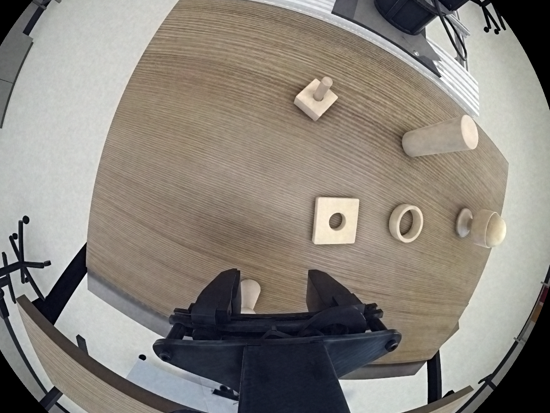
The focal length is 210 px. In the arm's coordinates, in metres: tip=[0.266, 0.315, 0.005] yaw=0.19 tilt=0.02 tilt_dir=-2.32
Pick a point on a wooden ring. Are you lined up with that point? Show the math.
Wooden ring: pixel (394, 224)
Where the gripper would land: (270, 246)
Gap right in the picture ≈ 0.132 m
Gap up in the picture ≈ 0.021 m
Picture right, in the arm's axes = (cos(yaw), sin(yaw)) = (cos(0.19), sin(0.19)) = (0.982, 0.189)
Picture up, in the arm's axes = (-sin(yaw), cos(yaw)) = (-0.189, 0.982)
Move = gap right * picture right + gap up * picture up = 0.132 * (0.982, 0.189) + 0.021 * (-0.189, 0.982) = (0.126, 0.046) m
Target = tip + move = (0.266, 0.315) + (0.126, 0.046) = (0.392, 0.361) m
Distance to move = sqrt(0.126^2 + 0.046^2) = 0.134 m
Lined up (within 0.02 m)? 0.134 >= 0.02, so no
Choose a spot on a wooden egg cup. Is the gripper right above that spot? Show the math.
Wooden egg cup: pixel (464, 219)
Where the gripper would land: (270, 246)
Gap right in the picture ≈ 0.271 m
Gap up in the picture ≈ 0.019 m
Picture right, in the arm's axes = (cos(yaw), sin(yaw)) = (cos(0.19), sin(0.19)) = (0.982, 0.189)
Picture up, in the arm's axes = (-sin(yaw), cos(yaw)) = (-0.189, 0.982)
Move = gap right * picture right + gap up * picture up = 0.271 * (0.982, 0.189) + 0.019 * (-0.189, 0.982) = (0.263, 0.070) m
Target = tip + move = (0.266, 0.315) + (0.263, 0.070) = (0.529, 0.385) m
Distance to move = sqrt(0.263^2 + 0.070^2) = 0.272 m
Lined up (within 0.02 m)? 0.272 >= 0.02, so no
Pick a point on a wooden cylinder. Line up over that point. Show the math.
Wooden cylinder: pixel (443, 141)
Where the gripper would land: (270, 246)
Gap right in the picture ≈ 0.151 m
Gap up in the picture ≈ 0.103 m
Picture right, in the arm's axes = (cos(yaw), sin(yaw)) = (cos(0.19), sin(0.19)) = (0.982, 0.189)
Picture up, in the arm's axes = (-sin(yaw), cos(yaw)) = (-0.189, 0.982)
Move = gap right * picture right + gap up * picture up = 0.151 * (0.982, 0.189) + 0.103 * (-0.189, 0.982) = (0.129, 0.130) m
Target = tip + move = (0.266, 0.315) + (0.129, 0.130) = (0.395, 0.445) m
Distance to move = sqrt(0.129^2 + 0.130^2) = 0.183 m
Lined up before moving (within 0.02 m)? 0.183 >= 0.02, so no
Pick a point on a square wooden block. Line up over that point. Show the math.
Square wooden block: pixel (348, 217)
Where the gripper would land: (270, 246)
Gap right in the picture ≈ 0.076 m
Gap up in the picture ≈ 0.030 m
Picture right, in the arm's axes = (cos(yaw), sin(yaw)) = (cos(0.19), sin(0.19)) = (0.982, 0.189)
Picture up, in the arm's axes = (-sin(yaw), cos(yaw)) = (-0.189, 0.982)
Move = gap right * picture right + gap up * picture up = 0.076 * (0.982, 0.189) + 0.030 * (-0.189, 0.982) = (0.069, 0.044) m
Target = tip + move = (0.266, 0.315) + (0.069, 0.044) = (0.335, 0.359) m
Distance to move = sqrt(0.069^2 + 0.044^2) = 0.082 m
Lined up before moving (within 0.02 m)? 0.082 >= 0.02, so no
